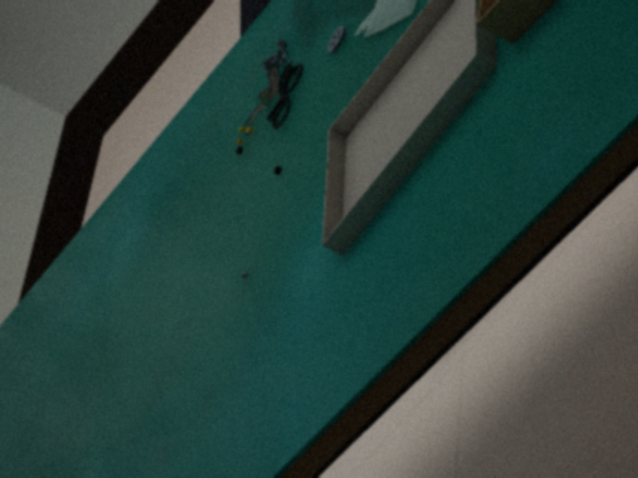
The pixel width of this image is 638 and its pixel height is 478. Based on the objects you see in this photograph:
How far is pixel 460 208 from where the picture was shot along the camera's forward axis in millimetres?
2842

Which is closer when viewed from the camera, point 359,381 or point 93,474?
point 359,381

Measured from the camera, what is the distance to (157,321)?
3.552m

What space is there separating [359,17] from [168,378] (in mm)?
452

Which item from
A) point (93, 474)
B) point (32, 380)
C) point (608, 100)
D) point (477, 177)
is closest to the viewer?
point (608, 100)

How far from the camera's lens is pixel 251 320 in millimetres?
3244

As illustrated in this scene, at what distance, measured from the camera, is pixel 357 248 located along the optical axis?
304.7 centimetres

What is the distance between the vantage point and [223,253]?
11.302 feet

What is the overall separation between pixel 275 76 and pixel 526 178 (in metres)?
0.874

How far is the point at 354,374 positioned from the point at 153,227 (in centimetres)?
90.3

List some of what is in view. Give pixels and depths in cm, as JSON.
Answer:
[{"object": "large clear bag", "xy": [378, 21], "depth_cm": 330.2}, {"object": "shallow cardboard tray", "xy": [423, 90], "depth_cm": 307.6}]

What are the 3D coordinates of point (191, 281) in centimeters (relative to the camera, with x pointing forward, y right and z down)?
(350.3, -14.4, 4.8)

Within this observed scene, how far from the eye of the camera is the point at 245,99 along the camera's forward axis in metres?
3.647

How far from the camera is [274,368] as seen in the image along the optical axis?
3109 millimetres

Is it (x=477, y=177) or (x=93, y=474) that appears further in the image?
(x=93, y=474)

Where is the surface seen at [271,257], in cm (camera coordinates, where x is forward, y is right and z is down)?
(328.2, -5.1, 2.0)

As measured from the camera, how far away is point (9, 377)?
4045 millimetres

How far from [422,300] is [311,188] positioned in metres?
0.468
